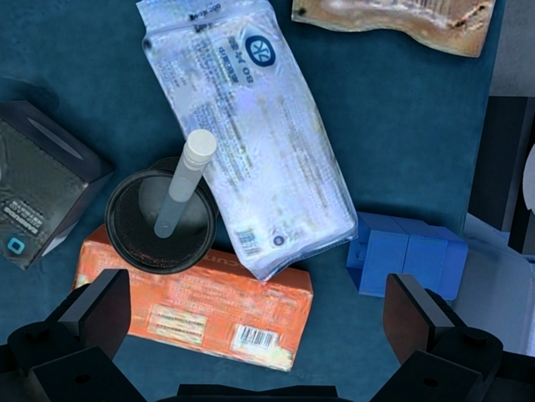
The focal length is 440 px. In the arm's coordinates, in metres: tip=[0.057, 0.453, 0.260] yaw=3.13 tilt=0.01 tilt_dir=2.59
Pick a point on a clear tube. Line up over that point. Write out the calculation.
Clear tube: pixel (186, 182)
Spot straight below the gripper: (258, 175)
Gap right in the image ≈ -0.050 m
Gap up in the image ≈ 0.003 m
Image right, in the arm's axes = (cos(yaw), sin(yaw)) = (cos(3.13), sin(3.13)) = (-1.000, 0.012)
Image up, in the arm's axes = (-sin(yaw), cos(yaw)) = (-0.012, -1.000)
Move = gap right × image right + gap up × image up = -0.050 × (-1.000, 0.012) + 0.003 × (-0.012, -1.000) = (0.050, -0.004) m
Target = tip + move = (0.057, 0.453) + (0.050, -0.004) = (0.107, 0.449) m
Length of the move = √(0.050² + (-0.004)²) = 0.050 m
Lined up before moving (within 0.02 m)? 0.050 ≥ 0.02, so no
